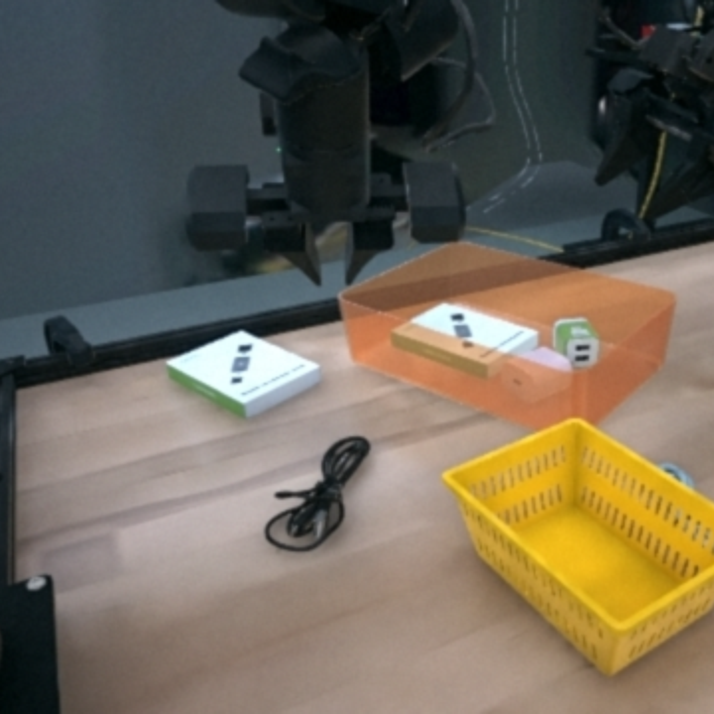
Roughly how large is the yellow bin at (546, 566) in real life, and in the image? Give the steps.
Real size ~ 14.8 cm
Opposite edges: (513, 443), (697, 617)
Size in the image = sqrt((697 - 513)**2 + (617 - 443)**2) = 253 px
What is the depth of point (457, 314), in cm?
77.1
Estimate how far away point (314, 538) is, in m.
0.51
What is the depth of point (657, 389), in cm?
67.2
